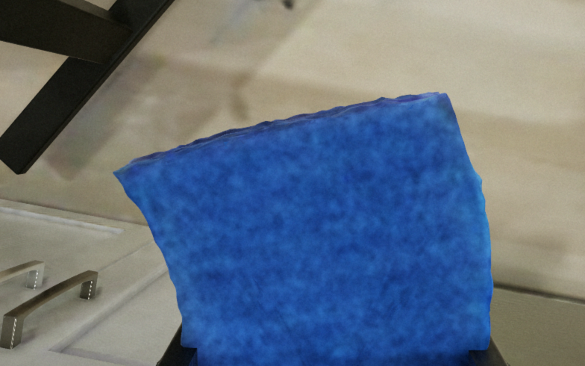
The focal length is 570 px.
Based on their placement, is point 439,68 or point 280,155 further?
point 439,68

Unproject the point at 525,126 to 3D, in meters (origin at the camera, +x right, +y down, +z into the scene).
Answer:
(0.439, -0.106, 1.048)

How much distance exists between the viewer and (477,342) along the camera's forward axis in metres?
0.112

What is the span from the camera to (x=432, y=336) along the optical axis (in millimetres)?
113

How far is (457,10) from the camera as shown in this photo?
1.042 m

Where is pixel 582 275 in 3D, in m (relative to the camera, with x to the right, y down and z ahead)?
(0.552, 0.176, 1.062)

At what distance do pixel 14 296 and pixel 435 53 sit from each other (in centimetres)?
79.7

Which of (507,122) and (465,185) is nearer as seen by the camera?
(465,185)

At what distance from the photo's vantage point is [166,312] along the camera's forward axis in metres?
0.653

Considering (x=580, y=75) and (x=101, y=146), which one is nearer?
(x=580, y=75)

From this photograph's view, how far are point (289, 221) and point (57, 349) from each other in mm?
472

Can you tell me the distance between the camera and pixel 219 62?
3.597 feet

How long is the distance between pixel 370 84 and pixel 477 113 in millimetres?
210

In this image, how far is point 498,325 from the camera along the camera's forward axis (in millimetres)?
747

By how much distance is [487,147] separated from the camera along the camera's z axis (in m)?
1.059

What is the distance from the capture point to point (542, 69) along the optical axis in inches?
40.77

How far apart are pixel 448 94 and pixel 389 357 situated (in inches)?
39.50
